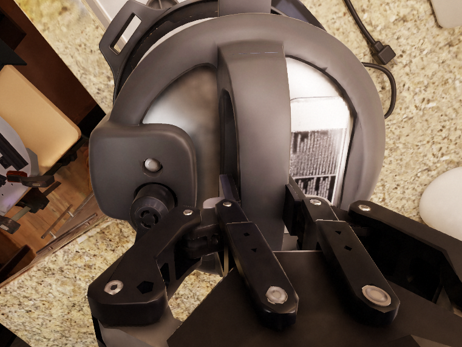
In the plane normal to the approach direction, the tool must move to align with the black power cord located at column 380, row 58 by 25.9 cm to the right and 8.6 cm up.
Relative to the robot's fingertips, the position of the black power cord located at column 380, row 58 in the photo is higher.
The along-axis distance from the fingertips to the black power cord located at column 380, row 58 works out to 30.6 cm.
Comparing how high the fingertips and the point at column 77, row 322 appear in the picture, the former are higher.
